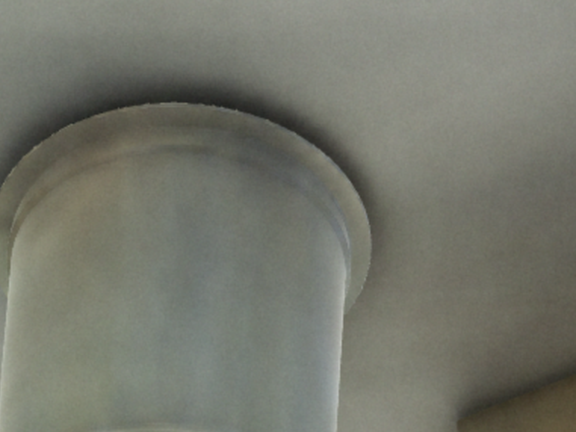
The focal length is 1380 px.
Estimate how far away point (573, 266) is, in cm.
18.8
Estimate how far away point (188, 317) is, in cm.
14.5
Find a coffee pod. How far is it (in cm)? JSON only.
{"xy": [216, 254], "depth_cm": 15.2}
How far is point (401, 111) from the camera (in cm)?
16.8
